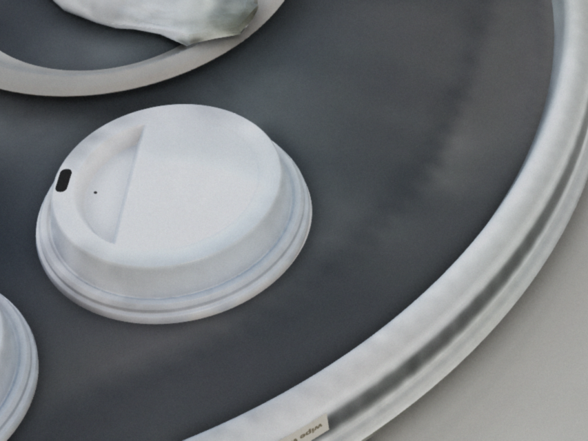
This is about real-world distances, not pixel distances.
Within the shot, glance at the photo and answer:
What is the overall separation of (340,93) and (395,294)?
0.325ft

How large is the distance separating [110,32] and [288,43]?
0.221 feet

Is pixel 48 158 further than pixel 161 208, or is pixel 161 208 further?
pixel 48 158

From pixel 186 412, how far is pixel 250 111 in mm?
136

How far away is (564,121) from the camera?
70.1 centimetres

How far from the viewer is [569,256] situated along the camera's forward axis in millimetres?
700

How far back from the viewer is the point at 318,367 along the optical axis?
2.128 feet

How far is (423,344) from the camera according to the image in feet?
2.119

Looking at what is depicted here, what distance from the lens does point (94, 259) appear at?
669mm

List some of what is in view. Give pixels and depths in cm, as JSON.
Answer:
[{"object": "white cup lid", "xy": [192, 224], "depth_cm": 67.4}]

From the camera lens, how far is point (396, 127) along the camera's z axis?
0.722 m

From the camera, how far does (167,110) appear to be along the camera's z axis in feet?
2.336

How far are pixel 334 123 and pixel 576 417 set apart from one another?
14.1 centimetres

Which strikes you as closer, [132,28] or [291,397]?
[291,397]

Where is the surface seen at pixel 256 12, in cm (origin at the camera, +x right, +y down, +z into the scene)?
(-1.3, -7.5, 75.4)

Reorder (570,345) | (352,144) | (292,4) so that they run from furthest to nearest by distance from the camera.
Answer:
(292,4) > (352,144) > (570,345)

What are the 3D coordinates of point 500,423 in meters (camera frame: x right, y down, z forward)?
(0.064, 0.063, 0.654)

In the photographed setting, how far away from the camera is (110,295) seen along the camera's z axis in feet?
2.201
